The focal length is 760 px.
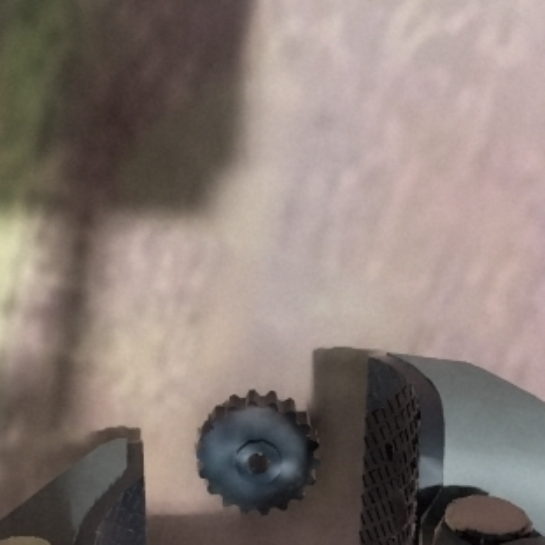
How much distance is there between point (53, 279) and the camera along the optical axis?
12.6 cm

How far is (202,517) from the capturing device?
135 millimetres

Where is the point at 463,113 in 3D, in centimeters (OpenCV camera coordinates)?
(3.0, -2.5, 12.2)

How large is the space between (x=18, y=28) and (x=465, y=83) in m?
0.069

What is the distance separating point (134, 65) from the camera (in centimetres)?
12.0

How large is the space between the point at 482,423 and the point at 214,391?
0.059 metres

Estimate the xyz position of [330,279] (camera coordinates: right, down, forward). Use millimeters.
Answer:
(10, 1, 127)

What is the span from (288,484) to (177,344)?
0.100 feet

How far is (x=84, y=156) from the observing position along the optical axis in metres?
0.123

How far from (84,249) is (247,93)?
0.036m

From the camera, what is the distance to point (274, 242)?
0.412 ft

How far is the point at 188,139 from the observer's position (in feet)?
0.402

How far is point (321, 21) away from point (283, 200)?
2.7cm

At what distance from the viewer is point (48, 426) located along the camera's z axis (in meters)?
0.131

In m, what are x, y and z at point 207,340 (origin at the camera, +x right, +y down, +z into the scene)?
(-0.011, 0.012, 0.129)

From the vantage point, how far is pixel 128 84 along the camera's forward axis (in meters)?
0.121

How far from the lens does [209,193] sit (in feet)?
0.407

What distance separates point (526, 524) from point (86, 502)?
5.6 centimetres
